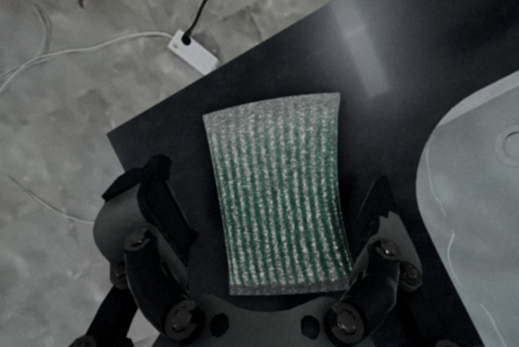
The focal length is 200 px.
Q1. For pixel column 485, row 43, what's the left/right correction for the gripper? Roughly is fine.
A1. right by 5 in

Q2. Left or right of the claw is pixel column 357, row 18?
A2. right

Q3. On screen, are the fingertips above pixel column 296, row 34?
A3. no

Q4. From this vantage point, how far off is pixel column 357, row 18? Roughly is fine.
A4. 5 in

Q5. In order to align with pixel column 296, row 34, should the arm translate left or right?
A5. right

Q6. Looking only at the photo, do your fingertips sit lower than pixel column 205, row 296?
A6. no

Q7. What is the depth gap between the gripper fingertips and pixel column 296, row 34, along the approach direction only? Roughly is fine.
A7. 3 in

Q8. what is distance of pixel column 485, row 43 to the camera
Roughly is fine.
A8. 5 in

